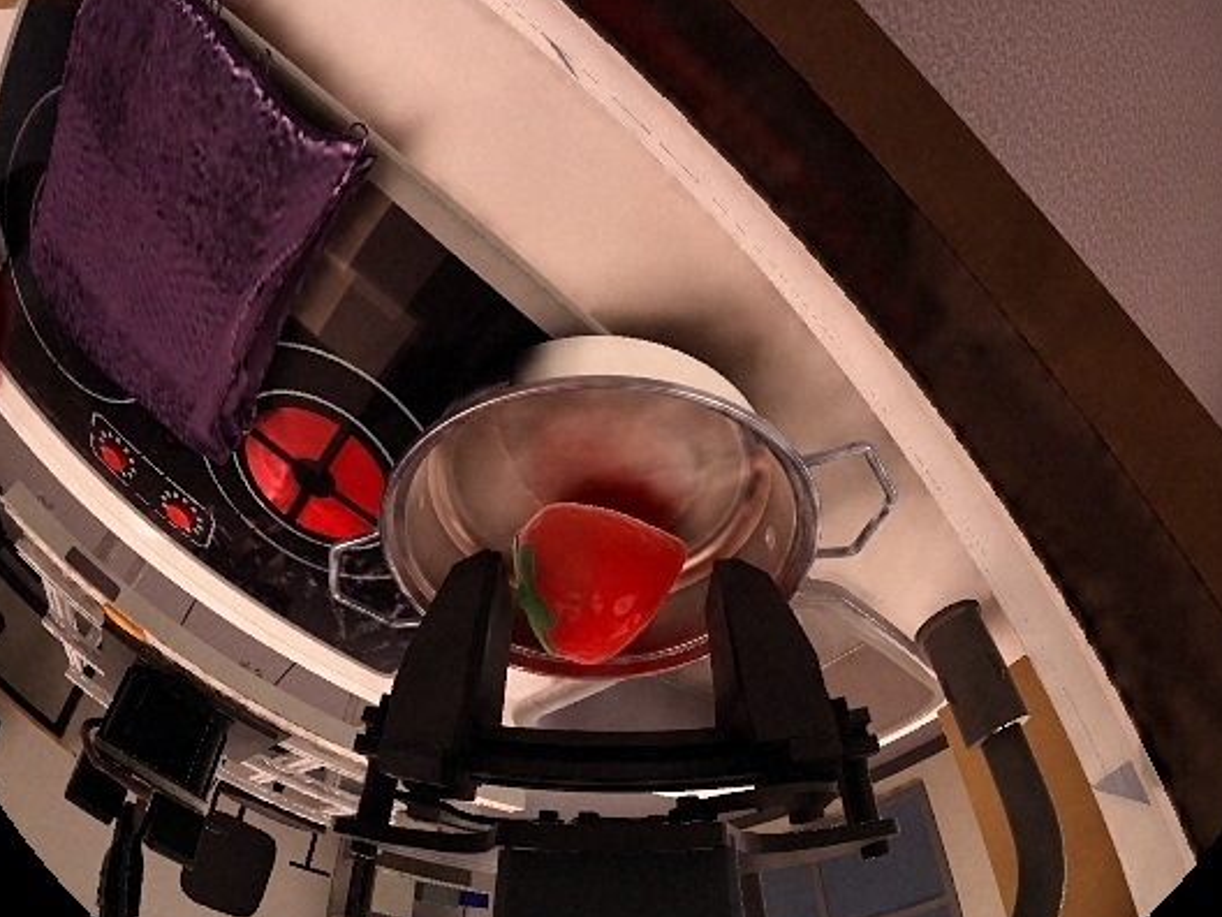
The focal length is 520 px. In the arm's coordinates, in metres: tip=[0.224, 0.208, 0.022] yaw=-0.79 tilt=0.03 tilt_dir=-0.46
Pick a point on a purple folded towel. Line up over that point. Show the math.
Purple folded towel: at (223, 195)
Going straight down, the gripper lands at: (613, 519)
Gap right in the image ≈ -0.083 m
Gap up in the image ≈ 0.095 m
Image right, in the arm's axes = (cos(yaw), sin(yaw)) = (cos(-0.79), sin(-0.79)) = (0.704, -0.710)
Image up, in the arm's axes = (-sin(yaw), cos(yaw)) = (0.710, 0.704)
Move = gap right × image right + gap up × image up = -0.083 × (0.704, -0.710) + 0.095 × (0.710, 0.704) = (0.009, 0.126) m
Goal = tip + move = (0.224, 0.208) + (0.009, 0.126) = (0.233, 0.334) m
Length of the move = √(0.009² + 0.126²) = 0.126 m
Already lined up (within 0.02 m)? 0.126 ≥ 0.02, so no
